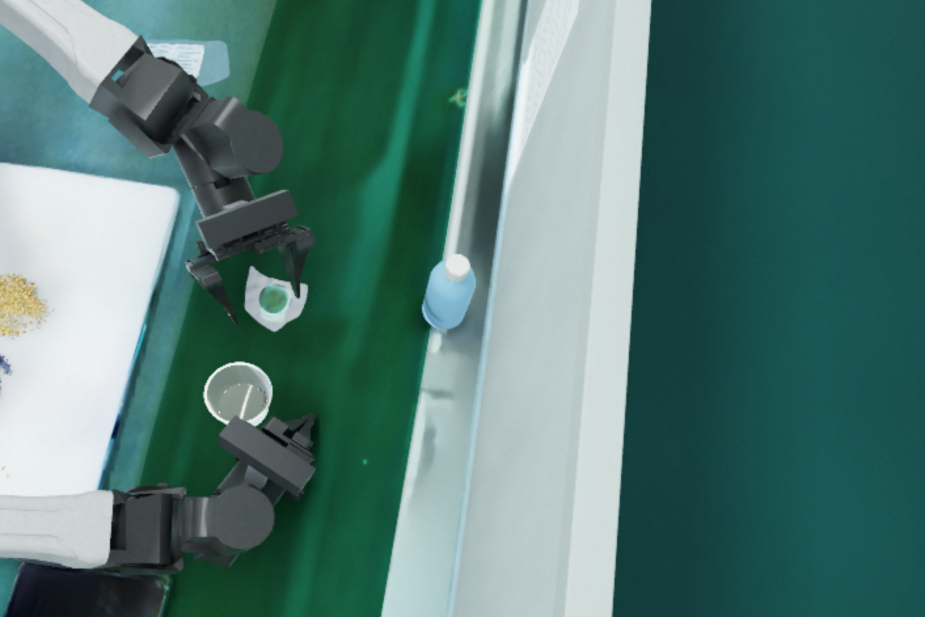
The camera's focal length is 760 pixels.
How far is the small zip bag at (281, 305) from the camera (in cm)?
91.5
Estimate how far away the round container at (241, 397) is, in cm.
82.7
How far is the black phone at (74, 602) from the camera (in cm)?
74.5
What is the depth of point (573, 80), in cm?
69.8
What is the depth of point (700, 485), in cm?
96.5
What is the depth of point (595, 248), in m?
0.496
